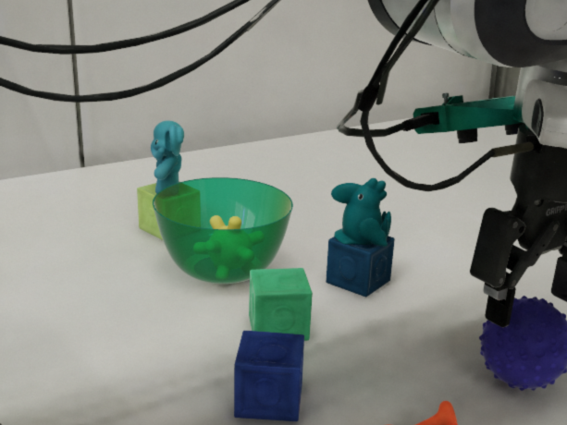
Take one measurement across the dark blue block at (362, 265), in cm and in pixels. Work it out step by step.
Physical size ≈ 7.4 cm
Opposite edges: (327, 263), (391, 267)
Size in pixels = √((391 − 327)² + (267 − 263)²) = 64 px
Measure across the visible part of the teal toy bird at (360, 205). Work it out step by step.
Physical size ≈ 6.5 cm
Opposite edges: (359, 184), (363, 244)
Size in pixels = √((363 − 359)² + (244 − 184)²) = 60 px
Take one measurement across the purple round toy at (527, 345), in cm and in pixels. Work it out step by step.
Physical size ≈ 8.3 cm
Opposite edges: (494, 373), (565, 314)
Size in pixels = √((565 − 494)² + (373 − 314)²) = 92 px
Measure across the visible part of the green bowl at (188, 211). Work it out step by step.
Physical size ≈ 13.3 cm
Opposite edges: (159, 230), (286, 230)
Size in pixels = 286 − 159 = 127 px
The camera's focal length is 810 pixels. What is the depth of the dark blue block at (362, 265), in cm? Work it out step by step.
Depth = focal length × physical size ÷ size in pixels = 810 × 7.4 ÷ 64 = 93.7 cm
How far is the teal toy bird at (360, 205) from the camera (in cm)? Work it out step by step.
Depth = focal length × physical size ÷ size in pixels = 810 × 6.5 ÷ 60 = 87.8 cm
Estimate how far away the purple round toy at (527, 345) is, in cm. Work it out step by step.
Depth = focal length × physical size ÷ size in pixels = 810 × 8.3 ÷ 92 = 73.1 cm
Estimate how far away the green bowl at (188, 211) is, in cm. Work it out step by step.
Depth = focal length × physical size ÷ size in pixels = 810 × 13.3 ÷ 127 = 84.8 cm
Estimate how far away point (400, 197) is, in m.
1.168
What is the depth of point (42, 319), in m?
0.792
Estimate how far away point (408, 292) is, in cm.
90.1
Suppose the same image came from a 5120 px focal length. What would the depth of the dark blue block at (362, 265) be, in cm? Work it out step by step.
Depth = focal length × physical size ÷ size in pixels = 5120 × 7.4 ÷ 64 = 592.0 cm
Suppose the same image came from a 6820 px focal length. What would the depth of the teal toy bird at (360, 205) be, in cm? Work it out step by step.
Depth = focal length × physical size ÷ size in pixels = 6820 × 6.5 ÷ 60 = 738.8 cm
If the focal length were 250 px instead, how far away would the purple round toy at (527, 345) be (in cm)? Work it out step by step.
Depth = focal length × physical size ÷ size in pixels = 250 × 8.3 ÷ 92 = 22.6 cm
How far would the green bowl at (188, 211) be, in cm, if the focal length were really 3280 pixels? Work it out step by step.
Depth = focal length × physical size ÷ size in pixels = 3280 × 13.3 ÷ 127 = 343.5 cm
